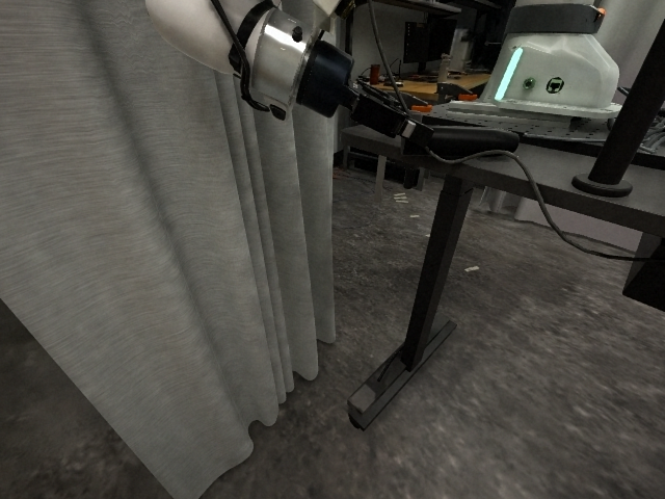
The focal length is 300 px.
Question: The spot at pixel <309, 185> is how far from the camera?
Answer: 888 mm

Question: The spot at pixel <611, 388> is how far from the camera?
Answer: 1170 mm

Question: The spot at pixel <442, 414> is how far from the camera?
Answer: 1069 mm

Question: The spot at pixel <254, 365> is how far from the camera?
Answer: 816 mm

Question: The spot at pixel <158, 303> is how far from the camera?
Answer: 536 mm

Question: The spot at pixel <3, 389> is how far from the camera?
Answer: 1098 mm

